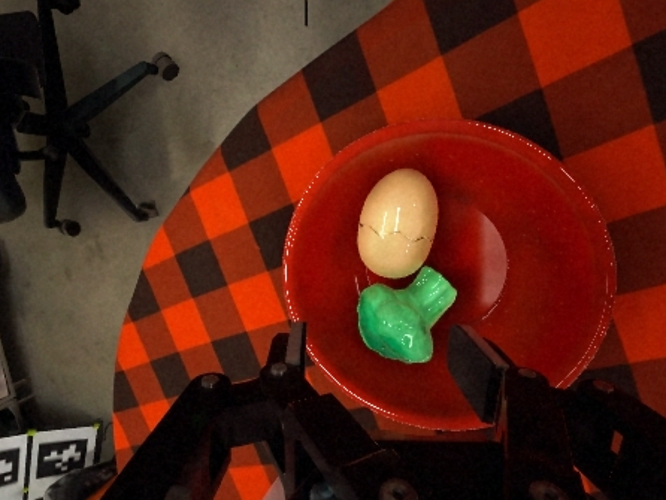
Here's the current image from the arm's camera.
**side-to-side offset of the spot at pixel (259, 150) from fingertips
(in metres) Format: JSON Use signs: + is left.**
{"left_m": 0.067}

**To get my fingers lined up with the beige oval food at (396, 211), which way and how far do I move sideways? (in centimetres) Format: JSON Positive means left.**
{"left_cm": -1.7}

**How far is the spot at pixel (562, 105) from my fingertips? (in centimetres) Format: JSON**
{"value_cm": 16.2}

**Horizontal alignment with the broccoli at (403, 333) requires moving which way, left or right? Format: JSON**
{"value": "right"}

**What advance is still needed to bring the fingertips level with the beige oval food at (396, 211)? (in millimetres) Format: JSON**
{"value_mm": 50}

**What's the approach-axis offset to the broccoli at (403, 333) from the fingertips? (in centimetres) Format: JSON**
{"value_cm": 4.0}

